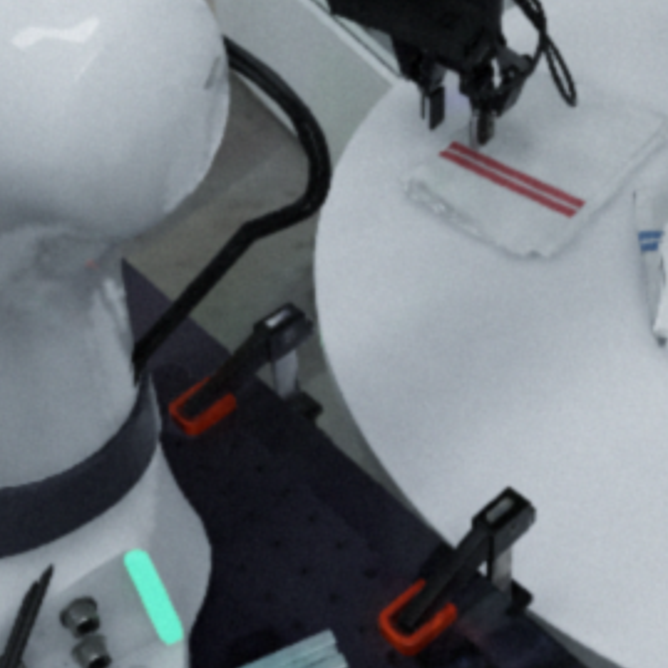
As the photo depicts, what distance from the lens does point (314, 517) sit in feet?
2.71

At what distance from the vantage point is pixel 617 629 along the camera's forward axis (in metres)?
0.85

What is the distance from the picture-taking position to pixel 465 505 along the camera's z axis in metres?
0.92

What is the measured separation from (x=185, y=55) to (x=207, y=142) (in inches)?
1.34

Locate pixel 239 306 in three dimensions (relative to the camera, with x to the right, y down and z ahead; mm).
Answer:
(-145, -44, 2147)

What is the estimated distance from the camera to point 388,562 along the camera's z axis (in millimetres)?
816

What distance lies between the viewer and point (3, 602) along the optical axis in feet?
2.08

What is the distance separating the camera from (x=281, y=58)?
233.3cm

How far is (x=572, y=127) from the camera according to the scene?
119.7 cm

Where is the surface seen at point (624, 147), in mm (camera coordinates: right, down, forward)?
(253, -161, 1172)

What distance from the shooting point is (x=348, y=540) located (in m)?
0.81

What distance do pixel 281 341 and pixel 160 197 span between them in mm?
430

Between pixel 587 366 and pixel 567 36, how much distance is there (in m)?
0.45

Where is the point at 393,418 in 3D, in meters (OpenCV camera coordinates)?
(0.043, 0.059, 0.980)

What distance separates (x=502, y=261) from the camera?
1.09 meters
